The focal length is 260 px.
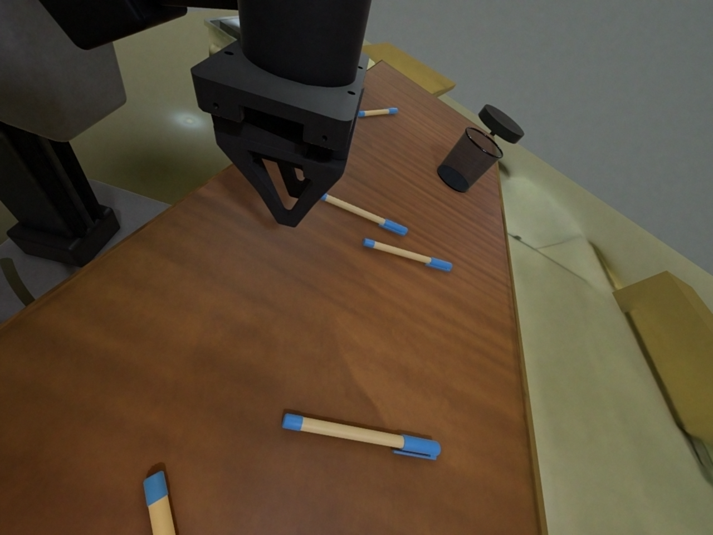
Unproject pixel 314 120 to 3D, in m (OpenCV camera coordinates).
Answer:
(-0.017, -0.060, 0.106)

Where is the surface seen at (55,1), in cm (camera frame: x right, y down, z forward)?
(-12.6, -11.1, 10.8)

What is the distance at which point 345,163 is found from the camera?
139 millimetres

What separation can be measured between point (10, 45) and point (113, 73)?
15.0 centimetres

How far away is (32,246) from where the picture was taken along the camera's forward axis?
61.0 cm

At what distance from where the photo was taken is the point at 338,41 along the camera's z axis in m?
0.109

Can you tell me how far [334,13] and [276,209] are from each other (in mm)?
111

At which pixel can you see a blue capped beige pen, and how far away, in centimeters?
(157, 497), 14.8 centimeters

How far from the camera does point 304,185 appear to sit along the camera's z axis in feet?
0.690

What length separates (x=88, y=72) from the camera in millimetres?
385

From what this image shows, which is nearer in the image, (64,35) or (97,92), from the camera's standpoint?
(64,35)

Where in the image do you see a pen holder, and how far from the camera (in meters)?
[459, 169], 0.506 meters

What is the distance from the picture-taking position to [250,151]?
0.447 ft

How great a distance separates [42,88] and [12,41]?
0.051 meters

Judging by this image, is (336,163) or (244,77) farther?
(336,163)

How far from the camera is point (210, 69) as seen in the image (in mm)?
103

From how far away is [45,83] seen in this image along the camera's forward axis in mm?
334

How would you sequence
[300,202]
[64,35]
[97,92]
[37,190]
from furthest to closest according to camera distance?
1. [37,190]
2. [97,92]
3. [64,35]
4. [300,202]

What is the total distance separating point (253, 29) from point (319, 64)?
29 millimetres
